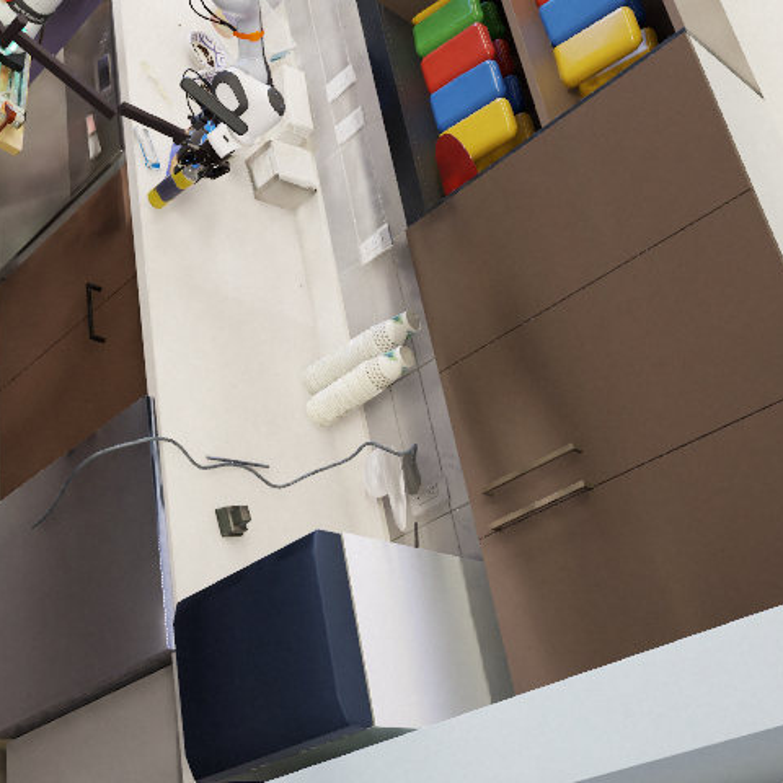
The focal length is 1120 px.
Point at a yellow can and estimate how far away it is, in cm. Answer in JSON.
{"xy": [185, 178], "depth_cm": 283.1}
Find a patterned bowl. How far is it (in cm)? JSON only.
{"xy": [193, 38], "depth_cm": 338.3}
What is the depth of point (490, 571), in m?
2.147
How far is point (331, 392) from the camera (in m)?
2.933
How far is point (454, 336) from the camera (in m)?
2.353
